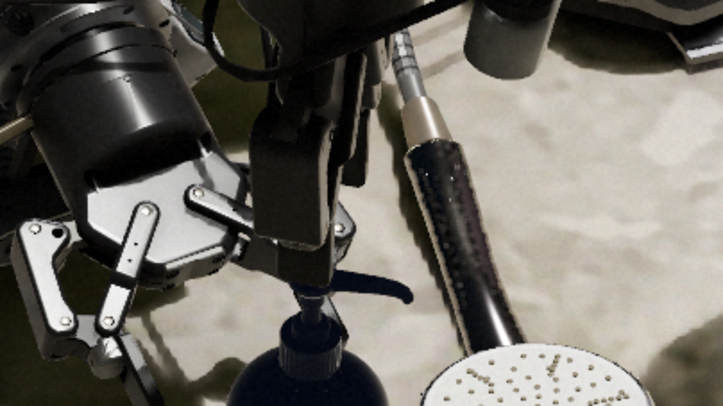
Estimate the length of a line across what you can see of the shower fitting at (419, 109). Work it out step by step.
True span: about 2.0 cm
Endpoints: (401, 113), (438, 105)
Span in pixels = sqrt((438 - 401)^2 + (113 - 105)^2) = 38 px
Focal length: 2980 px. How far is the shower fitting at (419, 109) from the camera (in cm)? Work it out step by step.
Depth = focal length * true span / span in pixels = 2980 * 2.0 / 38 = 156.8 cm
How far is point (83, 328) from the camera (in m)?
1.311
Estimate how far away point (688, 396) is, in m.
1.476
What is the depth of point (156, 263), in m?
1.332
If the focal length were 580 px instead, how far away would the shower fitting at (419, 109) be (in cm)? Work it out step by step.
Depth = focal length * true span / span in pixels = 580 * 2.0 / 38 = 30.5 cm
